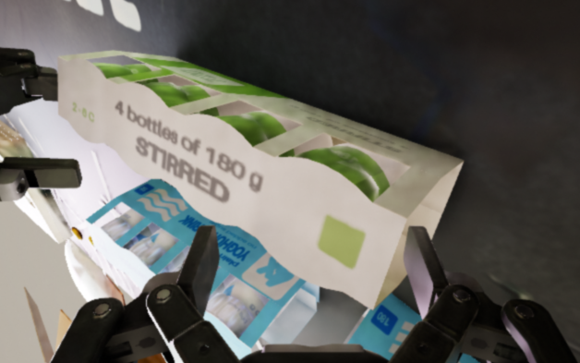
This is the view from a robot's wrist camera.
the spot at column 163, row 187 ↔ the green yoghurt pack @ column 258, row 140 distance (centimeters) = 32
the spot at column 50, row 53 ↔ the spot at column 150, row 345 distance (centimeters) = 54
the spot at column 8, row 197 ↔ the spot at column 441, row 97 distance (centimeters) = 26
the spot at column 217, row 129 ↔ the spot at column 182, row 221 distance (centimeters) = 26
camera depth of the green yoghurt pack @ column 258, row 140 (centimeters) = 18
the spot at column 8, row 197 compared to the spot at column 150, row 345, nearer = spot at column 150, row 345
